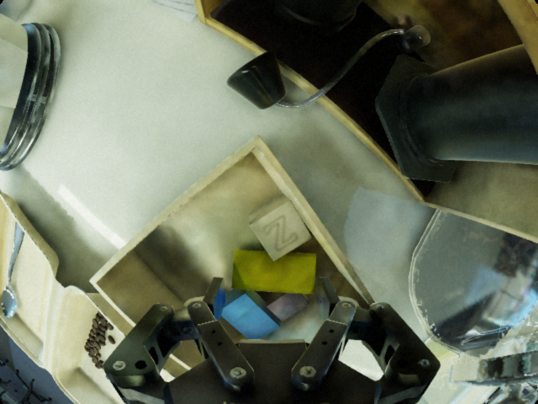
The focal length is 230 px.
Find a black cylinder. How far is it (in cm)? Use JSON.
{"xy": [498, 98], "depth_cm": 5.9}
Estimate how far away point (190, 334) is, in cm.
11.1
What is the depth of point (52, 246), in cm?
15.5
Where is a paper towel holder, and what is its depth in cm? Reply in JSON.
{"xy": [29, 98], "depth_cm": 10.5}
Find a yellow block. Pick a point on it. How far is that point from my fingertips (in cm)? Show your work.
Where the fingertips would meet: pixel (270, 284), depth ≈ 16.9 cm
Yellow block: pixel (252, 266), depth ≈ 15.9 cm
Forward = object depth − fingertip depth = 15.9 − 16.9 = -1.0 cm
Right of the fingertips ≈ -1.3 cm
Down from the fingertips ≈ -1.7 cm
Total distance = √(forward² + right² + down²) = √((-1.0)² + (-1.3)² + (-1.7)²) = 2.4 cm
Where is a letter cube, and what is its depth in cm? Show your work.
Location: (286, 228)
Edge pixels: (258, 239), (299, 214)
Span in the image = √((299 − 258)² + (239 − 214)²) = 48 px
Physical span ≈ 3.0 cm
Depth = focal length × physical span ÷ span in the image = 230 × 3.0 ÷ 48 = 14.4 cm
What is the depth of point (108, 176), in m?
0.153
